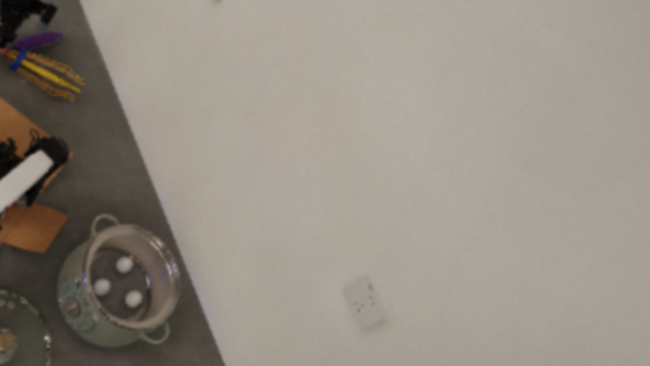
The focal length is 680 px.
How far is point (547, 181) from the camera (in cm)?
123.3
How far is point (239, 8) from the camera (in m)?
1.648
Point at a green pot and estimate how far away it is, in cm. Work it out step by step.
Pixel: (113, 329)
Opposite edges: (99, 345), (139, 226)
Size in pixels = √((139 - 99)² + (345 - 226)²) = 126 px
Physical size ≈ 26.4 cm
Distance = focal length · physical size / size in pixels = 680 · 26.4 / 126 = 142.5 cm
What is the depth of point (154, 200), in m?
1.824
